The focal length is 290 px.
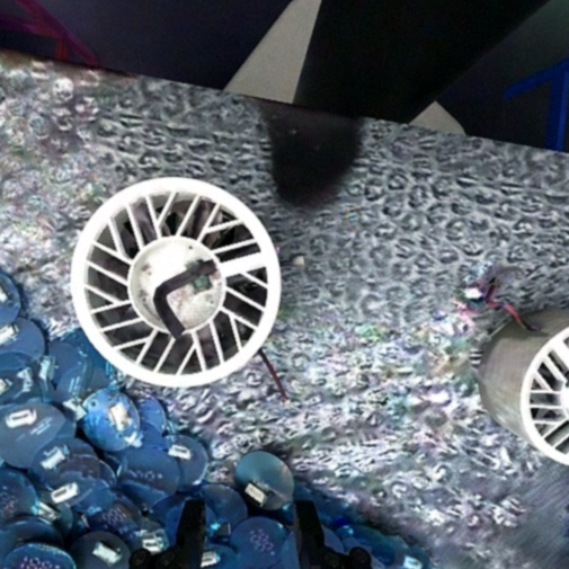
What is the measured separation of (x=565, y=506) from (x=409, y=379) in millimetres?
125

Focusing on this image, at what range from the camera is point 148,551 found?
9.2cm

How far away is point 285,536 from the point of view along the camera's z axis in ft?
0.51

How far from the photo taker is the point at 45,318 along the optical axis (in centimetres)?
14.0

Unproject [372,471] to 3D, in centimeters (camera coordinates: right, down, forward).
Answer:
(4.7, 11.1, 17.3)

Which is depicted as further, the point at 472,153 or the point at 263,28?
the point at 263,28

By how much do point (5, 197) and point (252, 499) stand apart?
0.21 meters

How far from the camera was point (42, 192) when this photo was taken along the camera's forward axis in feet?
0.45

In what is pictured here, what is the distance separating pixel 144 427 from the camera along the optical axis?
146 millimetres

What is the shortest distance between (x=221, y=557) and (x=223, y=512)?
0.073 ft

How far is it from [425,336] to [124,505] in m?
0.19

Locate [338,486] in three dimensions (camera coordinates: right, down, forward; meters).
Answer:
(0.028, 0.120, 0.171)

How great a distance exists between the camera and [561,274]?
0.597 feet

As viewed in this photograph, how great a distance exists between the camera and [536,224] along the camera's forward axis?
0.18 metres

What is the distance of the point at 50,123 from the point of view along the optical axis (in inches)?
5.35

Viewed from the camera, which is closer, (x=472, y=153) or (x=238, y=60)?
(x=472, y=153)

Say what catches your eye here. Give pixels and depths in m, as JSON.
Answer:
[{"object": "white fan housing", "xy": [161, 277], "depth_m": 0.104}]
